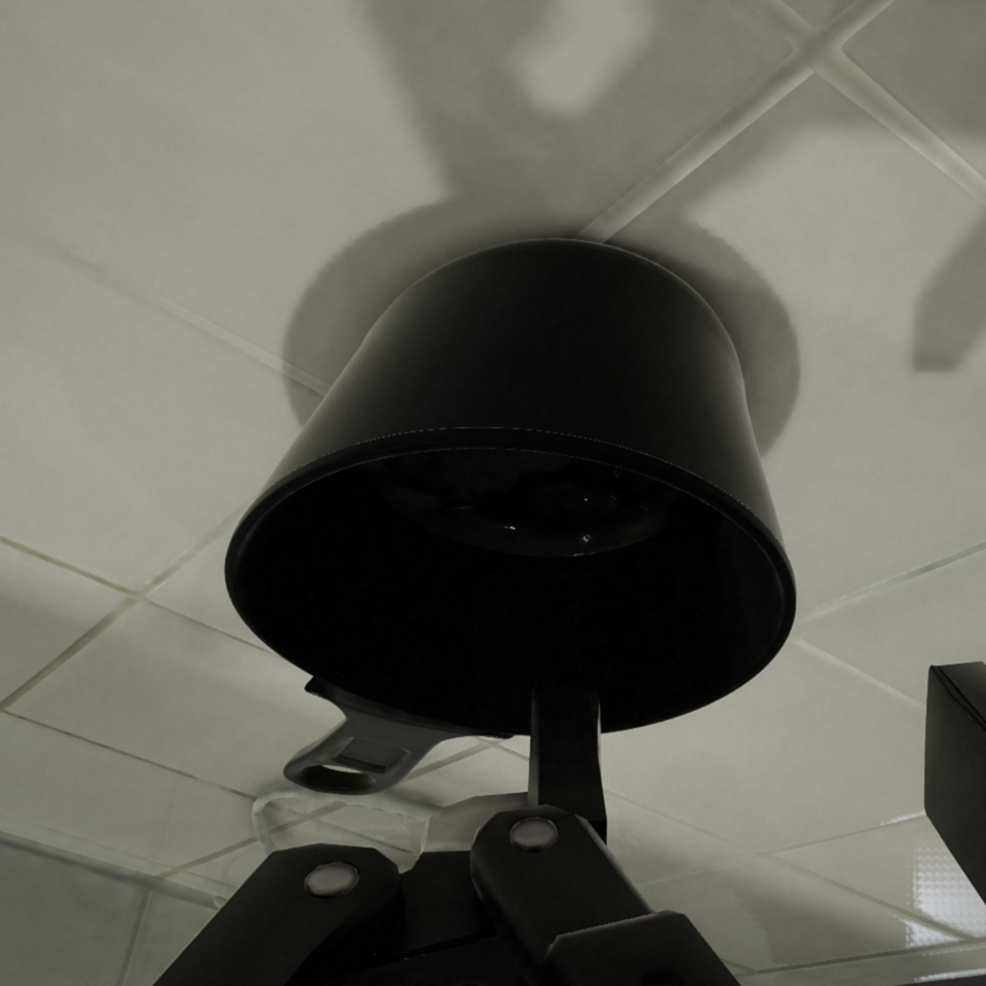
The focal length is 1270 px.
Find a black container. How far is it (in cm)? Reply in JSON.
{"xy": [576, 501], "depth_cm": 24.0}
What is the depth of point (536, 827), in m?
0.12
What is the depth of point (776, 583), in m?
0.19
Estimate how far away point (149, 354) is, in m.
0.23
